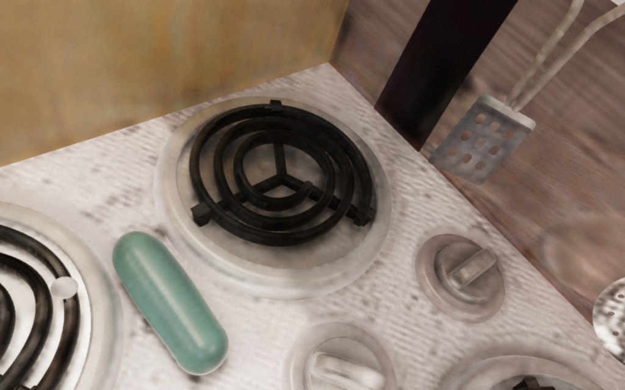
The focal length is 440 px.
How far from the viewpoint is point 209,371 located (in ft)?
0.57

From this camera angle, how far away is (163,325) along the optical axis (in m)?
0.17

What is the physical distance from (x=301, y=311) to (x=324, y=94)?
0.16 m

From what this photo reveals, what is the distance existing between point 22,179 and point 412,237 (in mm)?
209

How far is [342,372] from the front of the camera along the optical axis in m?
0.18

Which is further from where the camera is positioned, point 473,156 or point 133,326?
point 473,156

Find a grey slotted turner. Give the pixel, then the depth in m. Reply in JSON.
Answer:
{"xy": [467, 173], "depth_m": 0.214}

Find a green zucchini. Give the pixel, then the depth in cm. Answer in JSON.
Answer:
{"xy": [165, 309], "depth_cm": 17.4}

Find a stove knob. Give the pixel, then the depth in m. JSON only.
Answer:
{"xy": [464, 282], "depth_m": 0.226}

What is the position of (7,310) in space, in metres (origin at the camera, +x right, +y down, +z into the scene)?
(-0.114, 0.043, 0.163)

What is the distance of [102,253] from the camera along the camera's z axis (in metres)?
0.20

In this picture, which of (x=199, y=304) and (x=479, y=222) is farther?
(x=479, y=222)

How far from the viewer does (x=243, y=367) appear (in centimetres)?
19.0

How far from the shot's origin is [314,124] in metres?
0.27

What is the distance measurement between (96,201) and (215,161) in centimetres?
6.2

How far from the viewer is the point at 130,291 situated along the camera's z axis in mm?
180

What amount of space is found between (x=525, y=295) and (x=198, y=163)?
0.657ft

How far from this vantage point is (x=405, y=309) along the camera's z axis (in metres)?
0.23

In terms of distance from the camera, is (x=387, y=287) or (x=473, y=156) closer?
(x=473, y=156)

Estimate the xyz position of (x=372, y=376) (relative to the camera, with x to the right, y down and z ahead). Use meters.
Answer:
(0.025, 0.076, 0.182)
